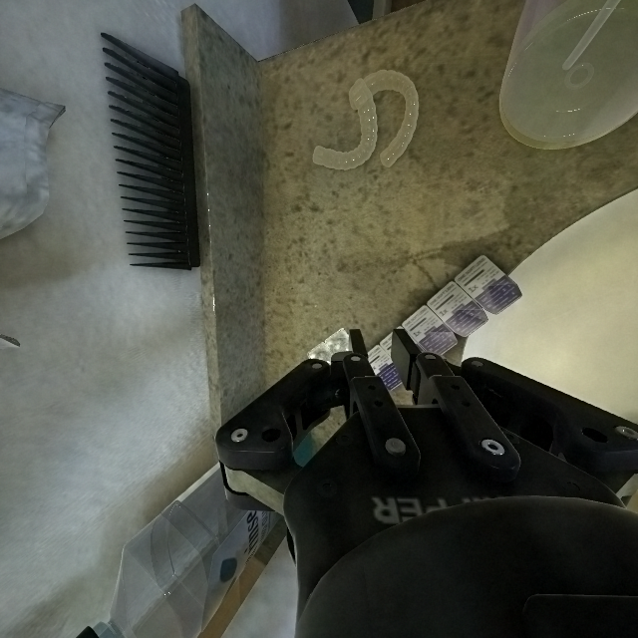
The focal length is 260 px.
Give the depth of the blister strip at <425, 328> relative to the camera. Answer in millimeters. Digits only.

239

What's the depth to the black comb at <174, 107> in millimeters? Digits only.

210

Distance, the black comb at <174, 107> to pixel <46, 74> in millimeters? Digits only.

76

How far is pixel <293, 314> from me, looking through this camera in millimeters? Digits only.

316

